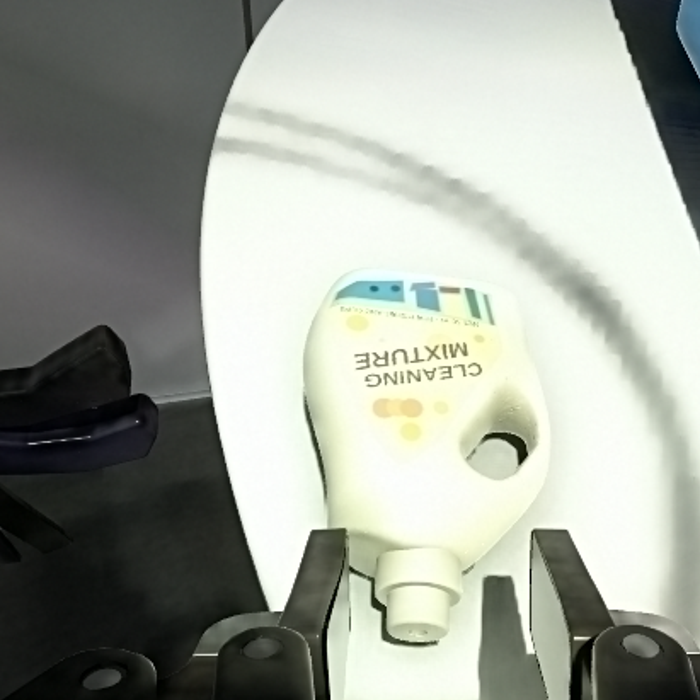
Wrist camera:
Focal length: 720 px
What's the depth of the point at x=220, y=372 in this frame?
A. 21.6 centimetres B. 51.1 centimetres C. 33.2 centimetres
A
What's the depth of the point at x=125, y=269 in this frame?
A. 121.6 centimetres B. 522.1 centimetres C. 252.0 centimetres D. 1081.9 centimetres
A
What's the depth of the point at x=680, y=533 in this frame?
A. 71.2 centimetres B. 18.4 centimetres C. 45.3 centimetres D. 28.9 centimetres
B
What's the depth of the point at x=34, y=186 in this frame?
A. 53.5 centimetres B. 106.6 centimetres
B
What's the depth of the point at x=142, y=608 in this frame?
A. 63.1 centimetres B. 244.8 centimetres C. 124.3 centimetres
C
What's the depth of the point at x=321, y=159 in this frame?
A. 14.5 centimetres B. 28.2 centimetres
B
